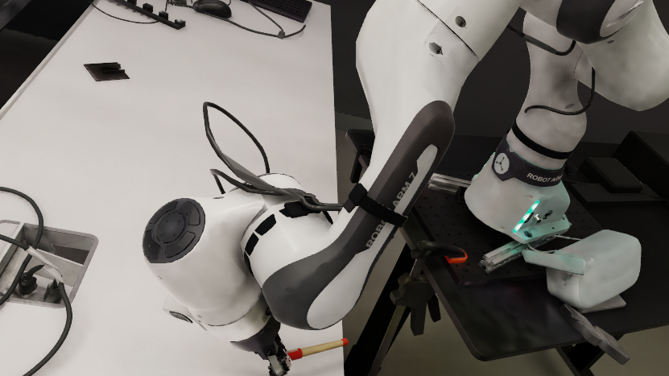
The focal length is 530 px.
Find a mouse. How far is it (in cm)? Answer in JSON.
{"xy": [212, 6], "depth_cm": 162.9}
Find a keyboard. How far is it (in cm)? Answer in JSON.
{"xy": [296, 11], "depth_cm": 183.6}
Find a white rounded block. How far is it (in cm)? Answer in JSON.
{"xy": [608, 258], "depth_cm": 92.0}
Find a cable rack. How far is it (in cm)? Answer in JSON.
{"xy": [132, 1], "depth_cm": 151.0}
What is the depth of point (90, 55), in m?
1.287
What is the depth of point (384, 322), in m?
1.200
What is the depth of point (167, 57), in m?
1.391
